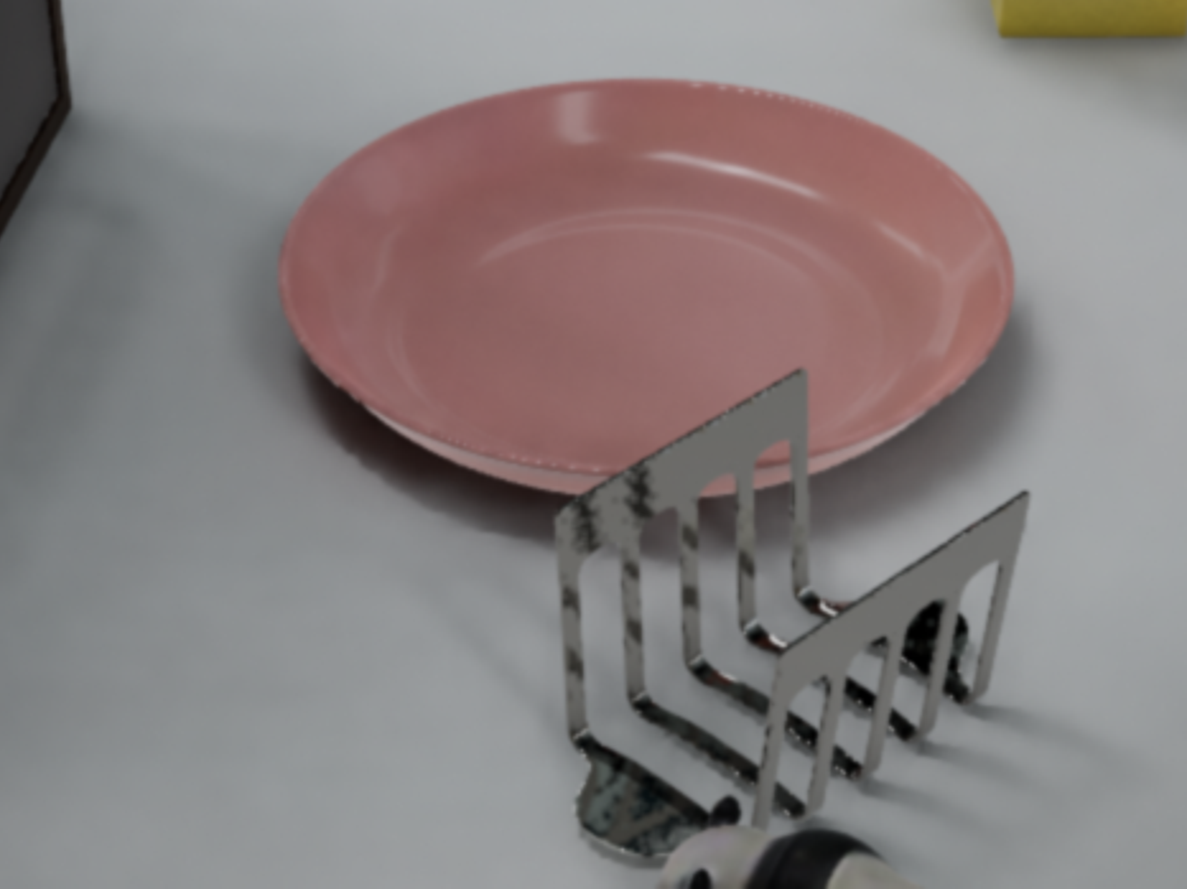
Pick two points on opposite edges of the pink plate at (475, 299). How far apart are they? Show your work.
Actual size ~ 19.7 cm
Edges: (283, 313), (1008, 249)
Size in pixels = sqrt((1008 - 283)**2 + (313 - 249)**2) = 728 px
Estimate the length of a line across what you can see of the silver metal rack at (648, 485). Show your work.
Actual size ~ 8.5 cm
Edges: (677, 439), (871, 774)
Size in pixels = sqrt((871 - 677)**2 + (774 - 439)**2) = 387 px
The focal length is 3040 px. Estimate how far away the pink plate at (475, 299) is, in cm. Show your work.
Depth = focal length * actual size / size in pixels = 3040 * 19.7 / 728 = 82.3 cm
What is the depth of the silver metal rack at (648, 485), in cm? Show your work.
Depth = focal length * actual size / size in pixels = 3040 * 8.5 / 387 = 66.8 cm
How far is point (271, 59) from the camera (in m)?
0.97
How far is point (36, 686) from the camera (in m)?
0.71
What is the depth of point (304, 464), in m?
0.79
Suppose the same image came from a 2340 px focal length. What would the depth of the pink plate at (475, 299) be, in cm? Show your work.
Depth = focal length * actual size / size in pixels = 2340 * 19.7 / 728 = 63.3 cm
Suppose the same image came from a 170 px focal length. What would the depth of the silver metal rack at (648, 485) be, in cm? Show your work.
Depth = focal length * actual size / size in pixels = 170 * 8.5 / 387 = 3.7 cm
